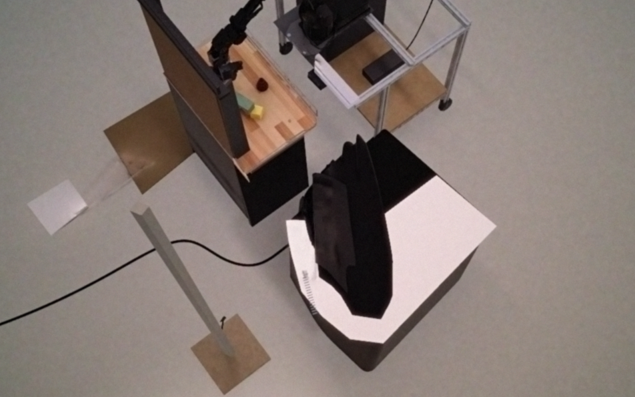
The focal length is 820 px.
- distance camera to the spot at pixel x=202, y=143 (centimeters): 251
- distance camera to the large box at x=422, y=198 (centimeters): 221
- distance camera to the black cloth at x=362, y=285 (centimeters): 210
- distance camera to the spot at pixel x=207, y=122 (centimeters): 221
